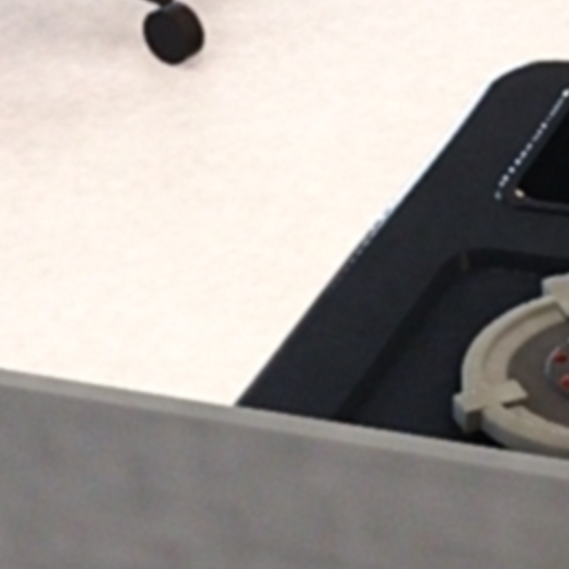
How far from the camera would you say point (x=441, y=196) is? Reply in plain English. The camera depth at point (x=441, y=196) is 0.82 m.
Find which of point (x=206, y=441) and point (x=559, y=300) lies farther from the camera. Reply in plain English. Of point (x=206, y=441) and point (x=559, y=300), the one with the larger depth is point (x=559, y=300).
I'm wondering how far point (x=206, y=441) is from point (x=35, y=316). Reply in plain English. The actual distance between point (x=35, y=316) and point (x=206, y=441) is close to 1.83 m.
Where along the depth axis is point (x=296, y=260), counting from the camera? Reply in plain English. Along the camera's viewing axis, point (x=296, y=260) is 2.25 m out.
